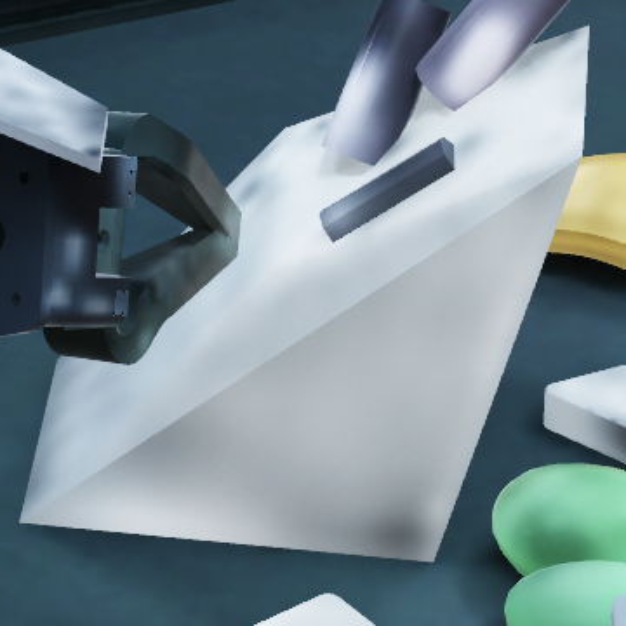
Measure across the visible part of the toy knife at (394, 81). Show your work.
True span ≈ 1.9 cm
Edge pixels: (353, 66), (420, 92)
Span in the image = sqrt((420 - 353)^2 + (92 - 66)^2) = 72 px
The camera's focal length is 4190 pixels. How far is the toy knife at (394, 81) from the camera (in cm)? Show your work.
Depth = focal length * true span / span in the image = 4190 * 1.9 / 72 = 110.6 cm
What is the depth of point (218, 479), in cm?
108.6
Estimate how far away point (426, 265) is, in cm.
103.4
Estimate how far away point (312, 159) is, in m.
1.10
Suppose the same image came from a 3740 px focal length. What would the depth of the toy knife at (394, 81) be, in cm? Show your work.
Depth = focal length * true span / span in the image = 3740 * 1.9 / 72 = 98.7 cm
